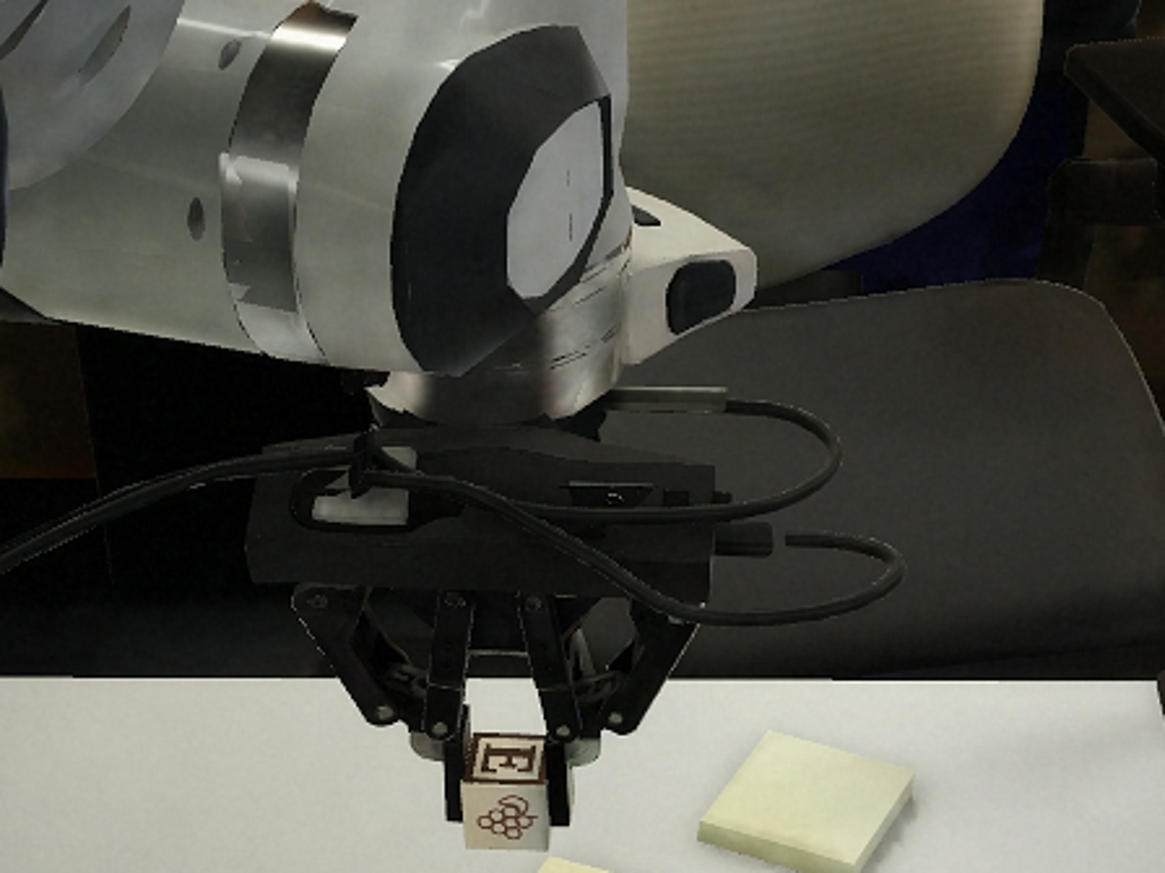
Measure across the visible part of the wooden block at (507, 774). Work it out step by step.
Real size ≈ 4.0 cm
Edges: (507, 733), (507, 848)
Size in the image = 848 − 733 = 115 px
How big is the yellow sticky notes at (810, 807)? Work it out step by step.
Real size ≈ 7.9 cm
Edges: (728, 782), (886, 830)
Size in the image = √((886 − 728)² + (830 − 782)²) = 165 px
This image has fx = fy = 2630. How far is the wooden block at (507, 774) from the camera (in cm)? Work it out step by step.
Distance from the camera = focal length × real size ÷ size in the image = 2630 × 4.0 ÷ 115 = 91.5 cm
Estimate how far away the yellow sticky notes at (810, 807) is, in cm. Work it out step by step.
Distance from the camera = focal length × real size ÷ size in the image = 2630 × 7.9 ÷ 165 = 125.9 cm
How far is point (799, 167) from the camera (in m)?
2.106
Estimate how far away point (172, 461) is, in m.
2.681
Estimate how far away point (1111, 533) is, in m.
1.852
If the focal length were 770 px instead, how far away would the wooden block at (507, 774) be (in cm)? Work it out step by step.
Distance from the camera = focal length × real size ÷ size in the image = 770 × 4.0 ÷ 115 = 26.8 cm
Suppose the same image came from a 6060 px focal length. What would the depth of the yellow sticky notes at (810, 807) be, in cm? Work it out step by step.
Distance from the camera = focal length × real size ÷ size in the image = 6060 × 7.9 ÷ 165 = 290.1 cm
